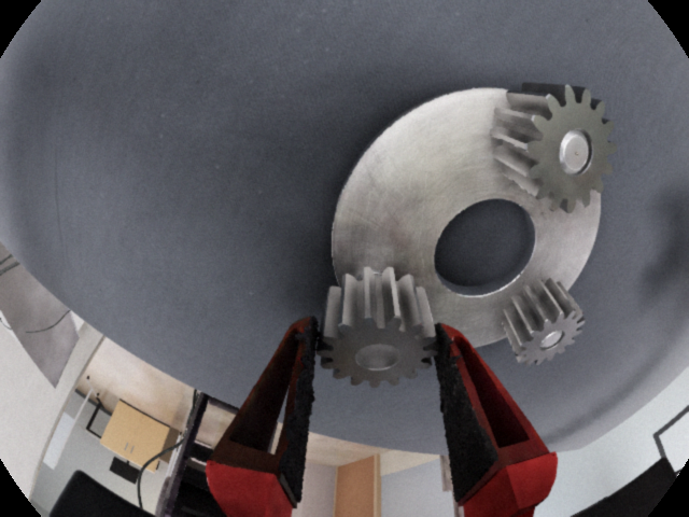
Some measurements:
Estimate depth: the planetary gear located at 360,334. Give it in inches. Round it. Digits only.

3

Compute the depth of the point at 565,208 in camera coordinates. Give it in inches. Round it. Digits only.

3

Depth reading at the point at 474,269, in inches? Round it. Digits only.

5

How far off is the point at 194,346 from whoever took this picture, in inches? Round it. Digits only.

7

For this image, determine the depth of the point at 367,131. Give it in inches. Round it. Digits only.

4

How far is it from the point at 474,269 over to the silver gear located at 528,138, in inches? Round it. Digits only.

3

